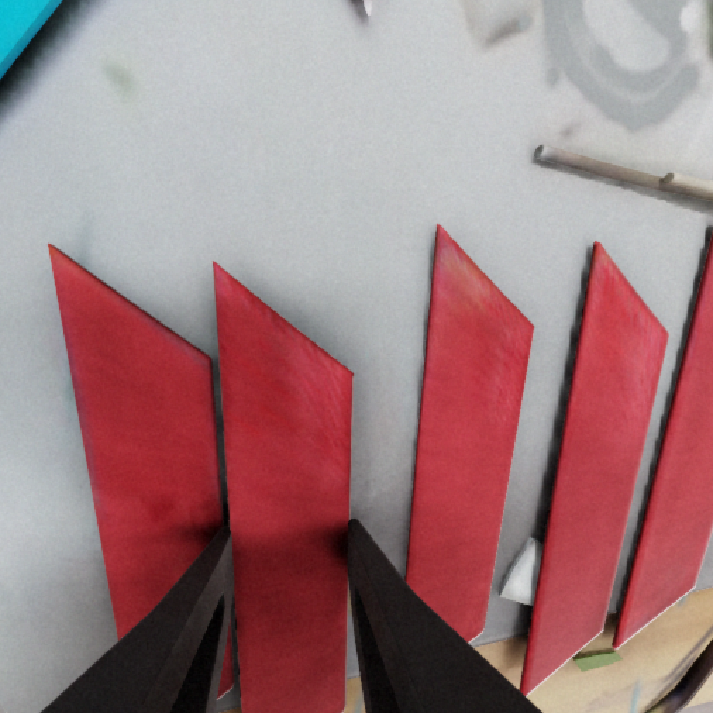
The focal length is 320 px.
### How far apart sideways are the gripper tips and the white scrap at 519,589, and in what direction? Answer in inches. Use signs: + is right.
3.2

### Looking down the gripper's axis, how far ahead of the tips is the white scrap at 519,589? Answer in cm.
1.1

